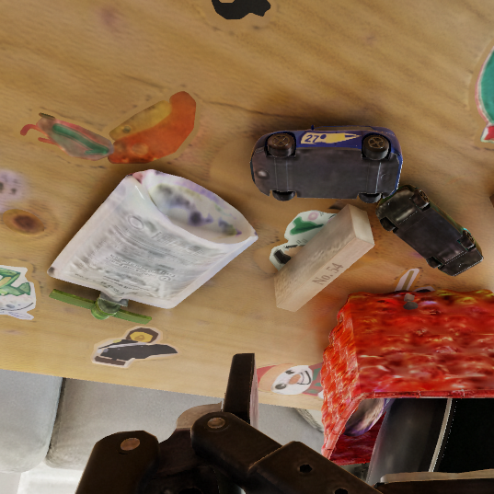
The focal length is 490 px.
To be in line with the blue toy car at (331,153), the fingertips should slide 1.2 centimetres to the left.
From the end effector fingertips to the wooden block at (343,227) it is 11.3 centimetres.
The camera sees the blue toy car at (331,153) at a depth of 21.1 centimetres.
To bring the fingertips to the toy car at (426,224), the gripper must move 4.6 centimetres to the right, 2.7 centimetres up and 10.9 centimetres forward.
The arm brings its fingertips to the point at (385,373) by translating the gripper 3.2 centimetres to the right, 6.9 centimetres down and 11.9 centimetres forward.
